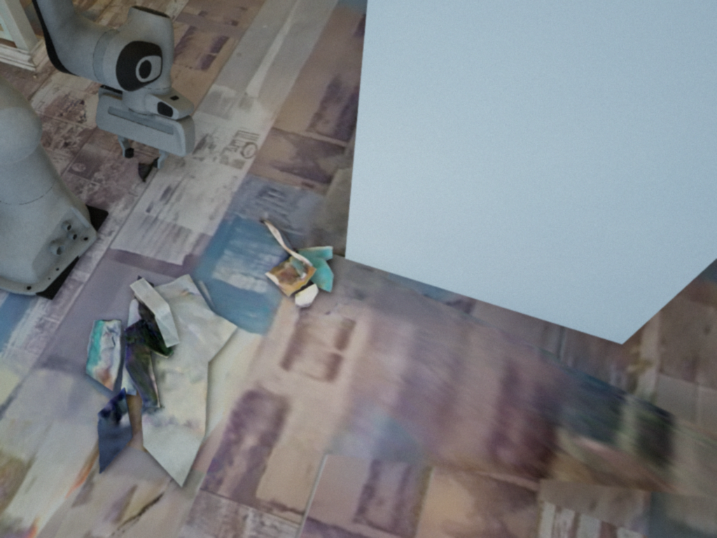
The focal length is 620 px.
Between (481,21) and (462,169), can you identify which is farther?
(462,169)

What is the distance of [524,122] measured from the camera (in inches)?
30.73

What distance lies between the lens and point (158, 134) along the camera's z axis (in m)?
1.195

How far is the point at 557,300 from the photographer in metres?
1.091

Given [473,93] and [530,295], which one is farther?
[530,295]

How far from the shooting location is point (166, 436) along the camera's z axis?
0.992 m

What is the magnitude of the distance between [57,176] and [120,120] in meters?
0.189

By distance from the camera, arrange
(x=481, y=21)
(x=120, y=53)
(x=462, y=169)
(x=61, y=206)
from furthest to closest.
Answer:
(x=61, y=206), (x=120, y=53), (x=462, y=169), (x=481, y=21)

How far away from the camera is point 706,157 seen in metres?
0.739

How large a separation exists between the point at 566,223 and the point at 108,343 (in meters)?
0.781

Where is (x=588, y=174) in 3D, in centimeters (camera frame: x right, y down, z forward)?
(30.6, -12.6, 82.0)

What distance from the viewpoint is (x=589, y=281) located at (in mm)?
1017

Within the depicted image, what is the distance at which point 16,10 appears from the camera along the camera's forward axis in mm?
1321

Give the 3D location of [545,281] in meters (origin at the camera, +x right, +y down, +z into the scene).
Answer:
(0.321, 0.022, 1.055)

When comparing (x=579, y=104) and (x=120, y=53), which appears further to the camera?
(x=120, y=53)

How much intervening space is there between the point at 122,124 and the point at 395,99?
0.646 metres

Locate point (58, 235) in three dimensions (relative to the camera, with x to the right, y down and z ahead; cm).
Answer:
(-54.3, -6.1, 111.4)

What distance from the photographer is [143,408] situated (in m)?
1.017

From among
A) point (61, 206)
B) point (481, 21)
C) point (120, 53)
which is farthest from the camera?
point (61, 206)

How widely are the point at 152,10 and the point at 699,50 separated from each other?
2.957 ft

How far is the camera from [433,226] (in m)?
1.024

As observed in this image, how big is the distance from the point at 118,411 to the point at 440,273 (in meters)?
0.604

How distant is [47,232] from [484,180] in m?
0.760
